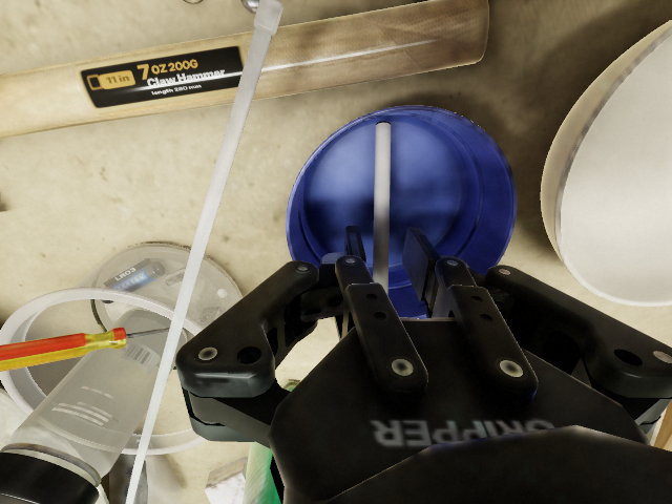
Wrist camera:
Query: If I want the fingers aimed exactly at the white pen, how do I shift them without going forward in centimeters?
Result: right by 0.3; up by 5.6
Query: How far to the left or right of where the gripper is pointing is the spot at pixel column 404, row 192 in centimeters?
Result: right by 1.8
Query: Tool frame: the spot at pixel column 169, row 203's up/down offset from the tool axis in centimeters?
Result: up by 1.3
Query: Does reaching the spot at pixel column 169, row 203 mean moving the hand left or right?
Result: left
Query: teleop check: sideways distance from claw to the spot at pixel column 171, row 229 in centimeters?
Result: left by 12.4
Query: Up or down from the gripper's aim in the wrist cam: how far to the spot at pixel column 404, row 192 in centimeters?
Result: up by 1.8
